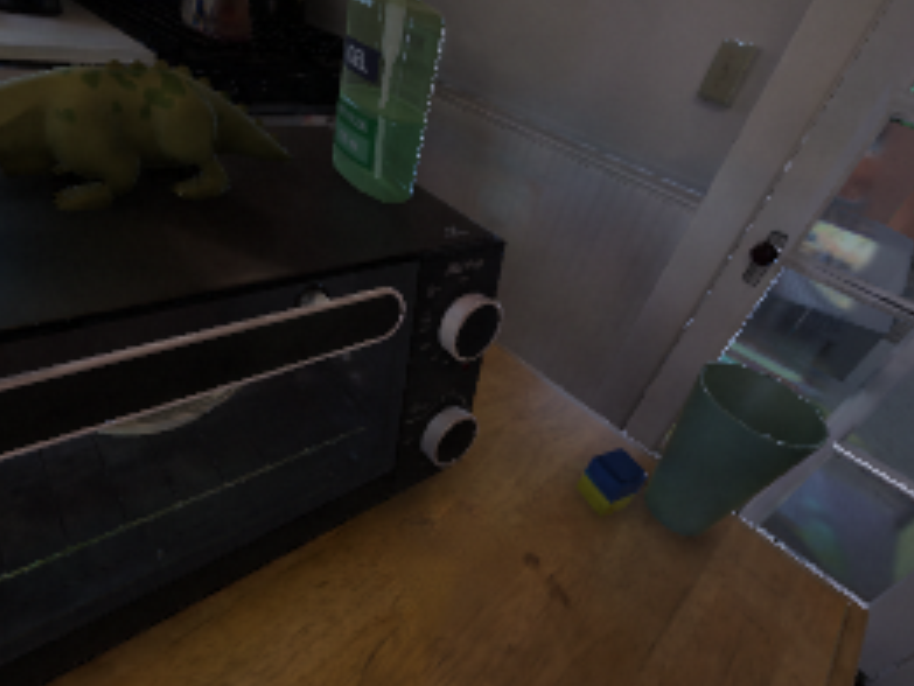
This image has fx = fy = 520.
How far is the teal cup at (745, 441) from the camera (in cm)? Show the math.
Actual size ~ 13.9 cm
Endpoints: (698, 534), (777, 378)
Size in the image = sqrt((777 - 698)**2 + (534 - 378)**2) = 175 px
Depth = focal length * actual size / size in the image = 520 * 13.9 / 175 = 41.3 cm
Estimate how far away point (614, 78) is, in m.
1.369
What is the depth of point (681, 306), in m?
1.388
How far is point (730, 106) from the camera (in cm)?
120.7
